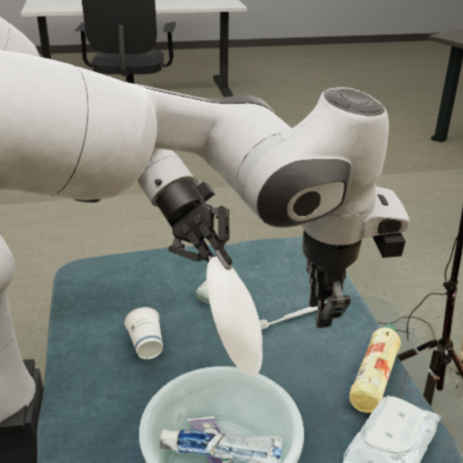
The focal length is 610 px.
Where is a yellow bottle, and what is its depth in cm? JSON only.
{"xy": [373, 383], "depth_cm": 111.7}
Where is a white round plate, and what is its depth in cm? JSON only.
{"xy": [231, 312], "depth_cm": 96.7}
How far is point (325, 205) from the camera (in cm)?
65.7
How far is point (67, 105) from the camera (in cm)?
46.1
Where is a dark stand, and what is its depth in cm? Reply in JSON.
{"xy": [447, 354], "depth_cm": 194.6}
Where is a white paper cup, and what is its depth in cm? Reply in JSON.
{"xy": [146, 336], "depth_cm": 122.0}
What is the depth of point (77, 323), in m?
1.337
